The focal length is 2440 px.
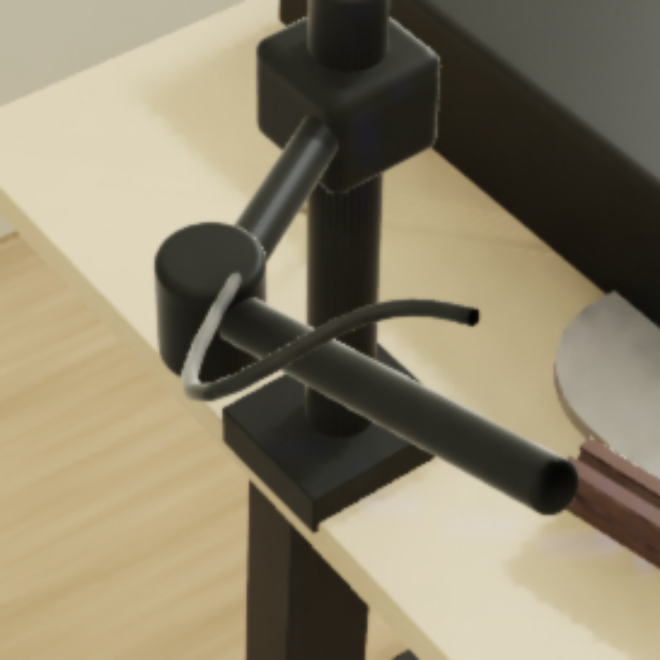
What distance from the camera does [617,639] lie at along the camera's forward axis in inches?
41.90

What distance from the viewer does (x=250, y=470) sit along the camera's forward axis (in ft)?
3.744

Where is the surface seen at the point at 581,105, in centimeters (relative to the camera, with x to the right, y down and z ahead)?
(12.1, -10.8, 117.9)

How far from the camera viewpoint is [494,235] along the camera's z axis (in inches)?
48.91

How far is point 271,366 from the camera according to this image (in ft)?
1.930

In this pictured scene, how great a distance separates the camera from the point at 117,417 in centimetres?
216.8

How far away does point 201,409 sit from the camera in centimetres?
115.8

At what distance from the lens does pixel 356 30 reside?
0.944 meters

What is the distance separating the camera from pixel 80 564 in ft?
6.733

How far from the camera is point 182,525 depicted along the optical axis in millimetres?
2083
